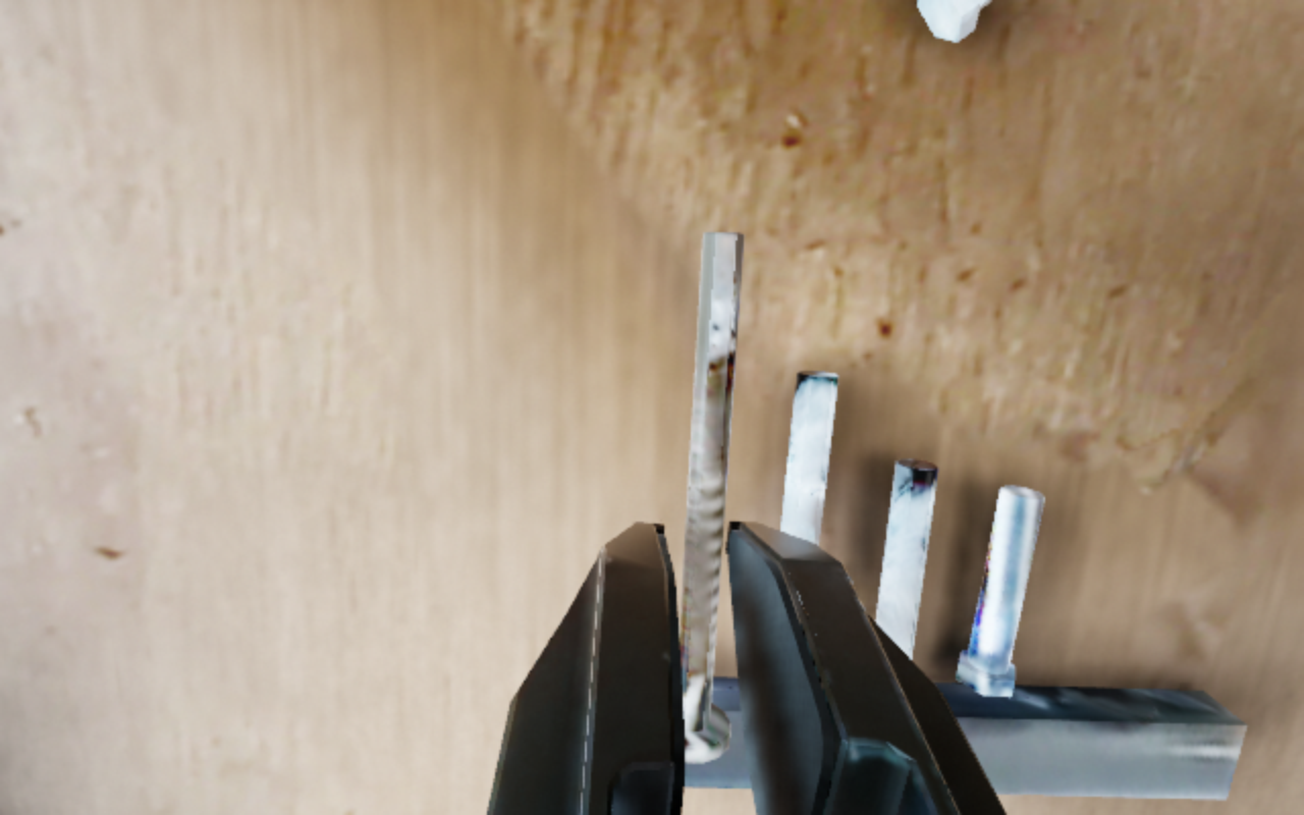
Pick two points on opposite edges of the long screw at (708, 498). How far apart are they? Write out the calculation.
Physical size ~ 8.0 cm
Edges: (702, 763), (716, 232)
Apparent size = sqrt((716 - 702)**2 + (763 - 232)**2) = 531 px
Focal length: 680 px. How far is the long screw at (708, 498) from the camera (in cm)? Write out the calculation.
Depth = focal length * physical size / apparent size = 680 * 8.0 / 531 = 10.2 cm
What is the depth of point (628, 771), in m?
0.05
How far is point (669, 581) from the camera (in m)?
0.08
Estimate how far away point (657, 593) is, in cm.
7.3
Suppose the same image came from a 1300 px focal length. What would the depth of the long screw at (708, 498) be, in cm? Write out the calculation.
Depth = focal length * physical size / apparent size = 1300 * 8.0 / 531 = 19.6 cm
